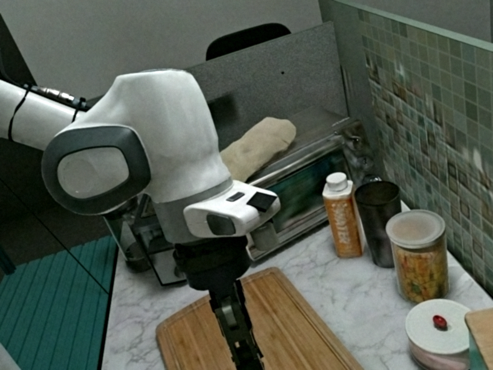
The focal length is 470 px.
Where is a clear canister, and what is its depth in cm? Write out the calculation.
Pixel: (425, 271)
Endpoints: (396, 273), (448, 266)
Span in the image = sqrt((448 - 396)**2 + (273 - 266)**2) = 52 px
True span ~ 9.1 cm
Depth = focal length * true span / span in the image = 470 * 9.1 / 52 = 82.2 cm
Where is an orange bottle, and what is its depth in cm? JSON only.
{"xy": [346, 234], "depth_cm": 102.2}
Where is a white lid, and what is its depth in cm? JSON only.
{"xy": [436, 324], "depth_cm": 75.3}
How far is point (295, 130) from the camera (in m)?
1.094
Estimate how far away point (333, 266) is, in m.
1.047
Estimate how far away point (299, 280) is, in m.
1.040
